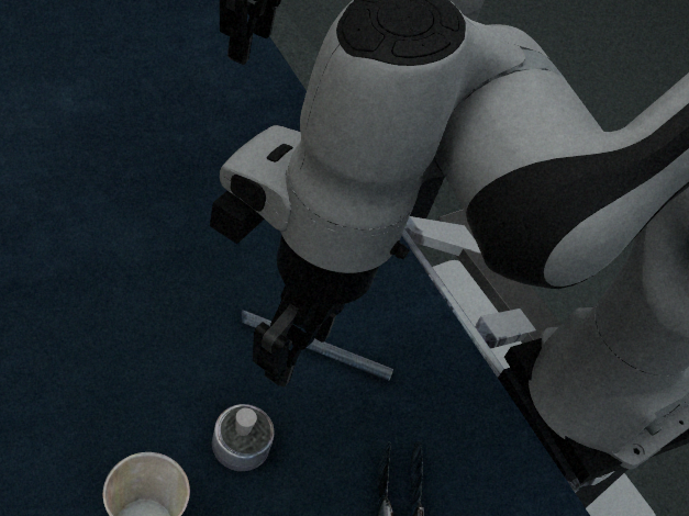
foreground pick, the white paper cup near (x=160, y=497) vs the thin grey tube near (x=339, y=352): The white paper cup.
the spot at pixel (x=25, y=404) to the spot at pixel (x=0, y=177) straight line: 12.6 inches.
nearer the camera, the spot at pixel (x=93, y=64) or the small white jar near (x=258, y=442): The small white jar near (x=258, y=442).
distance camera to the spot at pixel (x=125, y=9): 50.9 inches.
